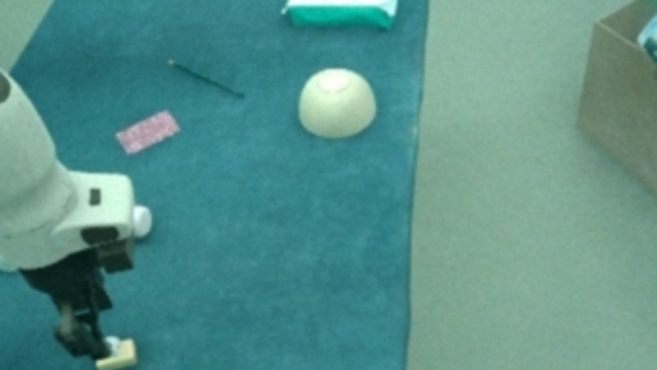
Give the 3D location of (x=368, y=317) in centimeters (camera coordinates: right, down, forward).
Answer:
(4.5, 15.1, 85.9)

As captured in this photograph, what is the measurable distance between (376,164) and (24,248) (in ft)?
1.668

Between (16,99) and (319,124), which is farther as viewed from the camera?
(319,124)

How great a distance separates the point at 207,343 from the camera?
0.859 meters

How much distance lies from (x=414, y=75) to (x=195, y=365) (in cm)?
54.8

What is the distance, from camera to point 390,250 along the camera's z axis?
921 mm

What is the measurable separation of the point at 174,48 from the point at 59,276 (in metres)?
0.654

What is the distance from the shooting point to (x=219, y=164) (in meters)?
1.058

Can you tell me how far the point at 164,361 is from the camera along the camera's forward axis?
33.42 inches

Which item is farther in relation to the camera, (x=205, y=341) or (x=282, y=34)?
(x=282, y=34)

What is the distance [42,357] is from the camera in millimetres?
870

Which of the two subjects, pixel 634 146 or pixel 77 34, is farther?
pixel 634 146

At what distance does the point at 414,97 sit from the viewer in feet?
3.634

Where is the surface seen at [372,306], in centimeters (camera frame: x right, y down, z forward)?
(5.0, 13.9, 86.9)

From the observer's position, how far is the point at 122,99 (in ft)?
3.880

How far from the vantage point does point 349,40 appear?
1.220 meters

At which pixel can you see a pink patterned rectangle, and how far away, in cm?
(158, 130), 111.8 cm

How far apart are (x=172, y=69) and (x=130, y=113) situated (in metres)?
0.111
